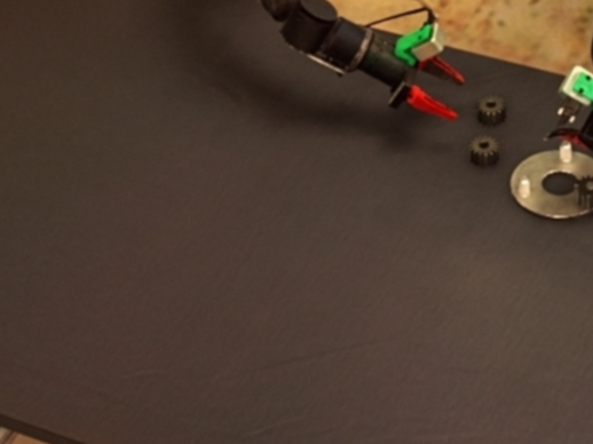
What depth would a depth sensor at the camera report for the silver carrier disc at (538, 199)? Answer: approx. 2.64 m
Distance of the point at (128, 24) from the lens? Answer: approx. 3.03 m
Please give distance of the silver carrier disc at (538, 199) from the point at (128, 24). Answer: approx. 0.77 m
